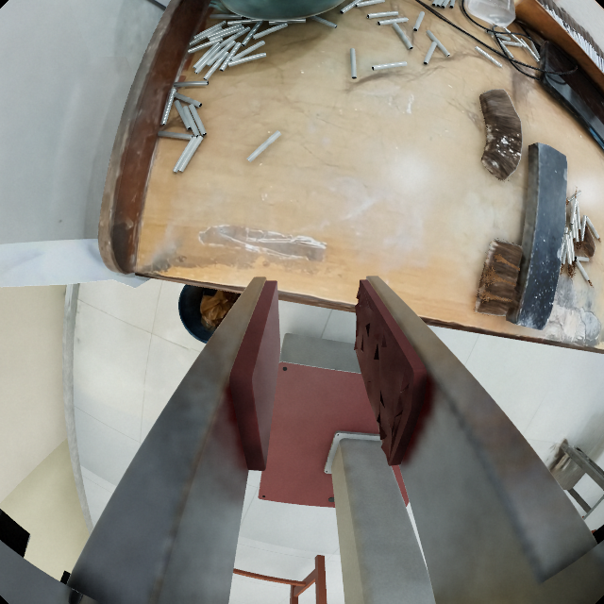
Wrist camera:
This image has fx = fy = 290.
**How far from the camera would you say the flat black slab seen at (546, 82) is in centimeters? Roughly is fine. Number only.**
16

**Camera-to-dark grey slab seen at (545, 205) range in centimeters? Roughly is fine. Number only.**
17

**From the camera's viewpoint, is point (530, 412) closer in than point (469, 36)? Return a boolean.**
False

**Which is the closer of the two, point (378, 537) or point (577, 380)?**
point (378, 537)

